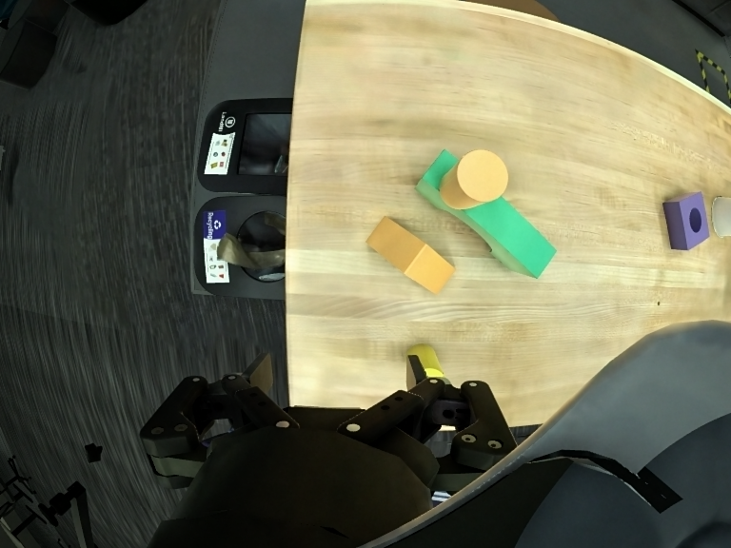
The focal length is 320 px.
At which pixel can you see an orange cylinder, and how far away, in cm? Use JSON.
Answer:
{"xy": [472, 177], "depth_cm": 20.6}

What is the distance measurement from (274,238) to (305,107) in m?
0.748

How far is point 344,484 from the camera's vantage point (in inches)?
2.20

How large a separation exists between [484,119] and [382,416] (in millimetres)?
359

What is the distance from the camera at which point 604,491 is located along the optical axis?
19mm

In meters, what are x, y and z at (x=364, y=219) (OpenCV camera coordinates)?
(-0.002, -0.063, 0.364)

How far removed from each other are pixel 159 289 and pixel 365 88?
1.543 m

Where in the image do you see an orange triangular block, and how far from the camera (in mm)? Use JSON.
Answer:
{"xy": [421, 266], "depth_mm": 325}

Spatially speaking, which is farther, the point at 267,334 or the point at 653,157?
the point at 267,334

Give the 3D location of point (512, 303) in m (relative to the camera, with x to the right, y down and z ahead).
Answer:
(0.181, 0.036, 0.367)

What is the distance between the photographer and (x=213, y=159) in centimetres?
81.5

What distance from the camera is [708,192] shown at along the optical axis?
1.054 feet

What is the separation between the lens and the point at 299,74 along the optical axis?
0.345 m

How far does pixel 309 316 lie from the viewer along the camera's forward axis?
1.254ft

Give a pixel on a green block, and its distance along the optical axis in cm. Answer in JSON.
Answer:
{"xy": [523, 246], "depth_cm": 28.5}

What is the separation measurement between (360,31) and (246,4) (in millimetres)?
1569

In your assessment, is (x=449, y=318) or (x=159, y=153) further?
(x=159, y=153)

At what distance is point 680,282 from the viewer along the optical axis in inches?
13.63

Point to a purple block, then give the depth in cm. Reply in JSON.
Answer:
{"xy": [680, 219], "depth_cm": 30.4}

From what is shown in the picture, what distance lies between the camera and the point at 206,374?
57.73 inches

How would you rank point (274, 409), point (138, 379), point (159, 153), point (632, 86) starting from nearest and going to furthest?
1. point (274, 409)
2. point (632, 86)
3. point (159, 153)
4. point (138, 379)
